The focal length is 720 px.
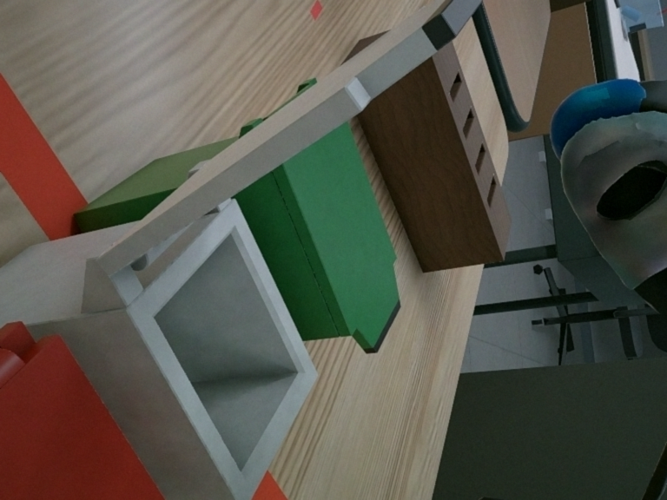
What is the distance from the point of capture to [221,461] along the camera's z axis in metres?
0.151

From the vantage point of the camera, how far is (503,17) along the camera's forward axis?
2.540ft

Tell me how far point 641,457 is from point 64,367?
1.151m

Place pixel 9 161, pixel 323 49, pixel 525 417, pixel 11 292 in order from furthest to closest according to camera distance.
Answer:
pixel 525 417, pixel 323 49, pixel 9 161, pixel 11 292

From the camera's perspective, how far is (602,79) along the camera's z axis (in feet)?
4.659

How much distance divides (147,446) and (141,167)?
0.122 meters

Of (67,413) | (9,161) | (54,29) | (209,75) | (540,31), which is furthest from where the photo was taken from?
(540,31)

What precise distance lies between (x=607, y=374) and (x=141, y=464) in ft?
4.141

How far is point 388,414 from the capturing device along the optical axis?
0.393 m

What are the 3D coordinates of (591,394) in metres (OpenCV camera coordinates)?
(0.445, 0.250, 1.240)

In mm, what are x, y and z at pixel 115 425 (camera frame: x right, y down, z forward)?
(-37, 30, 121)

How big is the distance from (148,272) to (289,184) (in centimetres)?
5.2

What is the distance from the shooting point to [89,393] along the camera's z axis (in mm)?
117

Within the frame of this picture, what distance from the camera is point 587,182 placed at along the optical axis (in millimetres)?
126

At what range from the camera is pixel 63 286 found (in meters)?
0.159

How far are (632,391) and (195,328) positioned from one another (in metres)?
1.175

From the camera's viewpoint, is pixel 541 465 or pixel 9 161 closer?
pixel 9 161

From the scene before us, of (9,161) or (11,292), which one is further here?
(9,161)

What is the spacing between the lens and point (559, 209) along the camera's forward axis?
55.22 inches

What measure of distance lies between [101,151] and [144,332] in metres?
0.116

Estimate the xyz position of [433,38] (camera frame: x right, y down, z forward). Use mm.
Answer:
(14, -29, 97)

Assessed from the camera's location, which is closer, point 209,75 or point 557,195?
point 209,75

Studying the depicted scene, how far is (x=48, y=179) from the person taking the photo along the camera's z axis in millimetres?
213
